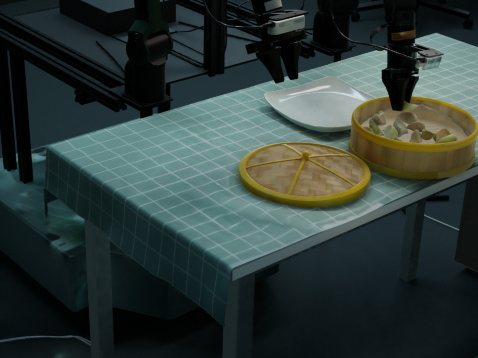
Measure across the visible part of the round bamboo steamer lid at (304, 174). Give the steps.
Real size ≈ 25.5 cm
Edge pixels: (238, 169), (370, 180)
Size in pixels = √((370 - 238)² + (180 - 169)²) = 132 px
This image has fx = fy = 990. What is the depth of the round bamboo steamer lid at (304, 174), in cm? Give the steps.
Distance = focal length × real size / size in pixels = 990 × 25.5 / 132 = 191.2 cm
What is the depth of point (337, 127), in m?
2.104
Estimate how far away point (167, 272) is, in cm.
178.8
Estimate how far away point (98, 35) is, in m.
2.702
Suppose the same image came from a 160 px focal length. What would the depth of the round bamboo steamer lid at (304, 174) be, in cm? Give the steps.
Distance = focal length × real size / size in pixels = 160 × 25.5 / 132 = 30.9 cm
